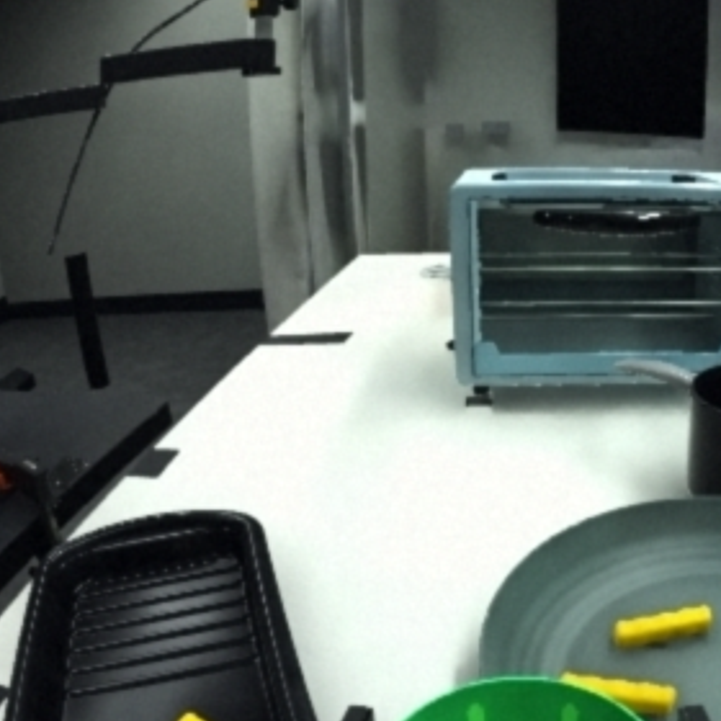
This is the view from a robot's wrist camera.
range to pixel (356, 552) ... 0.419 metres
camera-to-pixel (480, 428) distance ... 0.569 metres
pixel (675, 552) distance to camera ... 0.350 metres
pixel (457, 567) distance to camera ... 0.391 metres
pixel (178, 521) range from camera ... 0.425 metres
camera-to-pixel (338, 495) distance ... 0.489 metres
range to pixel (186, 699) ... 0.306 metres
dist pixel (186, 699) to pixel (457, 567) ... 0.180 metres
